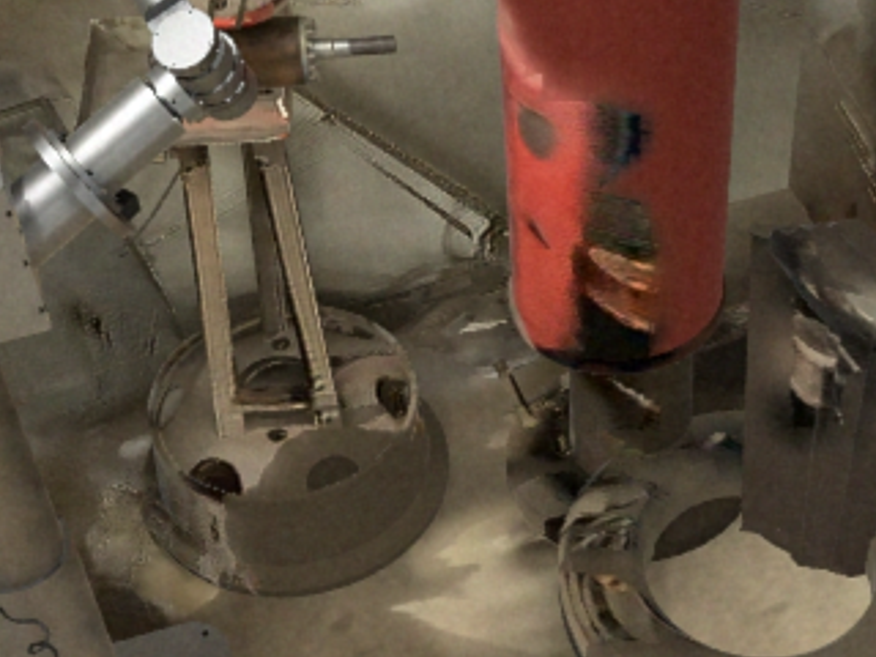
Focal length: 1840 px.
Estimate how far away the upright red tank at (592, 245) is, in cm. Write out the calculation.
Actual size ≈ 35.8 cm
Endpoints: (509, 245), (724, 245)
Size in the image = 724 - 509 = 215 px
Distance = focal length * actual size / size in the image = 1840 * 35.8 / 215 = 306.4 cm
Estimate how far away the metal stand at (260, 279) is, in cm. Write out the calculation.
Actual size ≈ 20.1 cm
Endpoints: (197, 291), (312, 270)
Size in the image = sqrt((312 - 197)^2 + (291 - 270)^2) = 117 px
Distance = focal length * actual size / size in the image = 1840 * 20.1 / 117 = 316.1 cm
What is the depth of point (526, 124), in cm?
281.9
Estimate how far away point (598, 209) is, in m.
2.868
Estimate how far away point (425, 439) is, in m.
3.608
